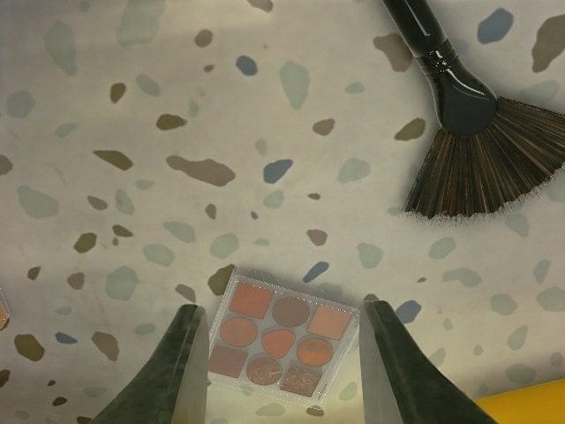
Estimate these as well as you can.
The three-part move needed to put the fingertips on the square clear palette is 0.4 centimeters left, 9.4 centimeters down and 14.7 centimeters forward.
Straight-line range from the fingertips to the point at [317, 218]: 15.1 centimeters.
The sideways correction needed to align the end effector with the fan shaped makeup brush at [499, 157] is 9.2 centimeters right.
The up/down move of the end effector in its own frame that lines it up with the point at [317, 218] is 2.2 centimeters down.
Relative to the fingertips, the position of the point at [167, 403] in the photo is lower.
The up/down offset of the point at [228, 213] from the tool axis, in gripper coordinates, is 1.9 centimeters down.
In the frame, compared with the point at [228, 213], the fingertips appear lower.
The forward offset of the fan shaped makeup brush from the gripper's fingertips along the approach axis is 13.3 centimeters.
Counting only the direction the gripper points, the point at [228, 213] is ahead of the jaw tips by 14.8 centimeters.
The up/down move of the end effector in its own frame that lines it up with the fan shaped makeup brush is 1.2 centimeters up.
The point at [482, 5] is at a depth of 26.0 centimeters.
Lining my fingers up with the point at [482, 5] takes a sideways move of 7.9 centimeters right.
